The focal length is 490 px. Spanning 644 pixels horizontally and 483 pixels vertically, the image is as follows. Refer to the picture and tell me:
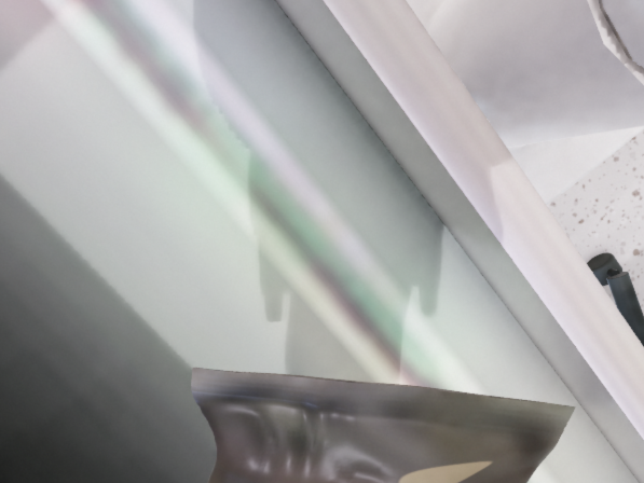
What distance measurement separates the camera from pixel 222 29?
0.835 ft

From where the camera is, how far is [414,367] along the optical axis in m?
0.279

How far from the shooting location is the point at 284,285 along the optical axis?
0.899ft

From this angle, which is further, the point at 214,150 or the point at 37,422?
the point at 37,422

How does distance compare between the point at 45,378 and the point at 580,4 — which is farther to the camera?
the point at 45,378

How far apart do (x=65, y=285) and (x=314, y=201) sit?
0.143 metres

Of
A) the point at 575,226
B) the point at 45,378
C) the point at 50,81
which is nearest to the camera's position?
the point at 50,81

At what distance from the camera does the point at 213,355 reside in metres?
0.282

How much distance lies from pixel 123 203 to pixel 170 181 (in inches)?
1.09

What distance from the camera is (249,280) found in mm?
274

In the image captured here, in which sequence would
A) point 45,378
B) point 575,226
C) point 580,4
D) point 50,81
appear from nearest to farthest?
point 580,4, point 50,81, point 45,378, point 575,226

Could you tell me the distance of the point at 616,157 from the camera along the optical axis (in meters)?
0.850

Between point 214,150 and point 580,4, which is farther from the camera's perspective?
point 214,150

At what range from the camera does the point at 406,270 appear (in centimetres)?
27.0

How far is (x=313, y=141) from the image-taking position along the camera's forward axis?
26.1 cm

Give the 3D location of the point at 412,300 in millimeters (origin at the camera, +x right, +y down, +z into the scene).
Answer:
(52, 34, 272)

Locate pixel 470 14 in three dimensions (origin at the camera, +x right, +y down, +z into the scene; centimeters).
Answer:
(10.6, -15.7, 34.9)

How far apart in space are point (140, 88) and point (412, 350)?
19.9cm

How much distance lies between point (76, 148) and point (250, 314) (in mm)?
122

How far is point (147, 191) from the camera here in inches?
10.58

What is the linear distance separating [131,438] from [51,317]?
8.3 centimetres

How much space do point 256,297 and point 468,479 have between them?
0.196 meters

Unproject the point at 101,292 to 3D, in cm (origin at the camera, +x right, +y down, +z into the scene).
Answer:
(-11.8, 2.9, 27.9)
